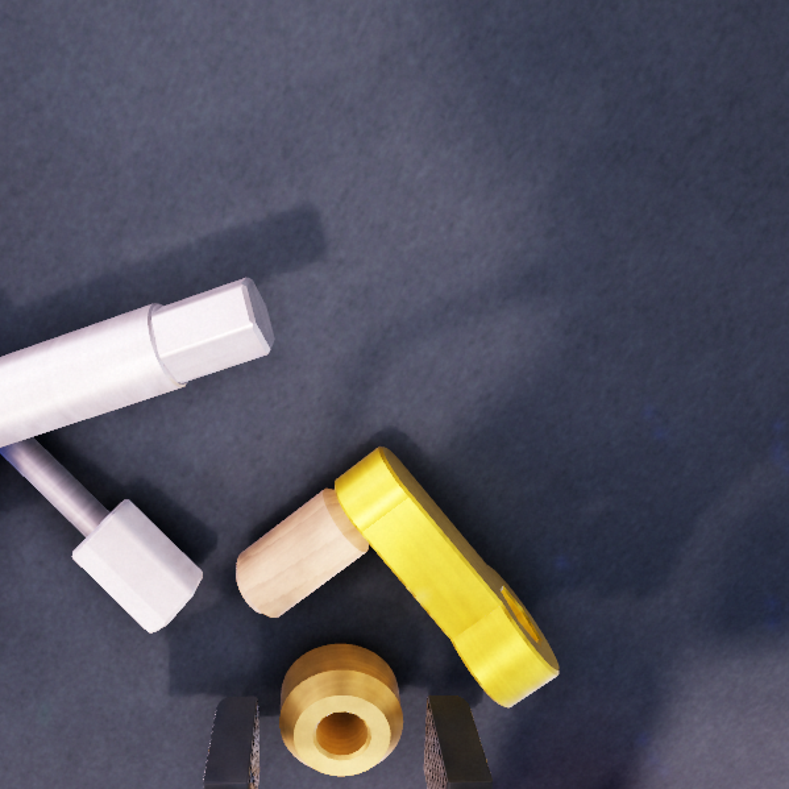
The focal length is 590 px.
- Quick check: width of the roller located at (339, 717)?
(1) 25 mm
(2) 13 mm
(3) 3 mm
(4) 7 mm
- (1)
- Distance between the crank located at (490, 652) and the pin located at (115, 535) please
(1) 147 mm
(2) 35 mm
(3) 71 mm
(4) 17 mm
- (3)
